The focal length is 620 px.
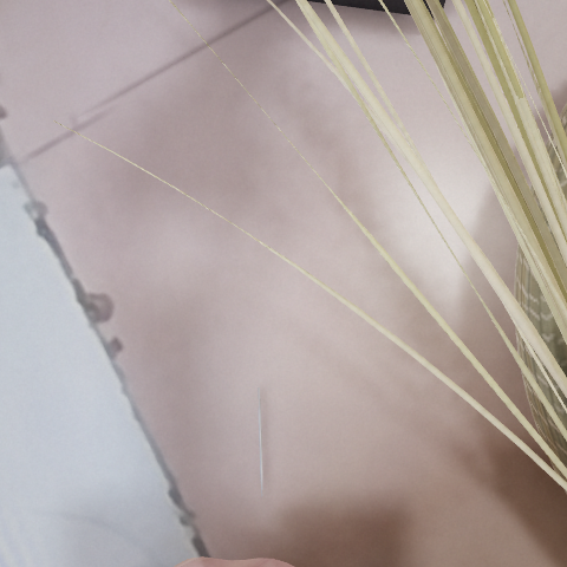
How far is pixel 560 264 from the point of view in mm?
200

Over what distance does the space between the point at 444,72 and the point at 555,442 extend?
16.5 centimetres

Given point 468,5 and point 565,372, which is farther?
point 565,372

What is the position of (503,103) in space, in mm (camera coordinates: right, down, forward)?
(62, -50, 178)

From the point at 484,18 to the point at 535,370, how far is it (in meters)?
0.145

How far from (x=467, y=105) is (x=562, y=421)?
0.143m

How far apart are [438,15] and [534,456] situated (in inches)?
6.00

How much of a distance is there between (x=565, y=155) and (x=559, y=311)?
49 mm

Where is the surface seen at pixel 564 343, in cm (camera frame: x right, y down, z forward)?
(10.9, 2.3, 24.6)

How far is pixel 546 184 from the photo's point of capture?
0.190 metres

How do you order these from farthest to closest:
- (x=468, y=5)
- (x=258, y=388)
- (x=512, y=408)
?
(x=258, y=388)
(x=512, y=408)
(x=468, y=5)

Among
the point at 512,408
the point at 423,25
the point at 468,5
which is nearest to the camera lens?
the point at 423,25

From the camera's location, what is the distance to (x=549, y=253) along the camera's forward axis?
20.0 centimetres

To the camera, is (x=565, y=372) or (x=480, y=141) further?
(x=565, y=372)

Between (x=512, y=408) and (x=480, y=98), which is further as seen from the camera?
(x=512, y=408)

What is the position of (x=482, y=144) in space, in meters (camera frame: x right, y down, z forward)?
(0.055, -0.038, 0.174)

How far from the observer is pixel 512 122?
179mm

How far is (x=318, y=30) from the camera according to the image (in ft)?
0.568

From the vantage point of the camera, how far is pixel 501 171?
17.6cm

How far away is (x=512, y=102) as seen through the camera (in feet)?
0.630

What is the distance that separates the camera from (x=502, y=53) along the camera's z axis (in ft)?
0.604

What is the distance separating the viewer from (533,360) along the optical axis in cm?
26.2
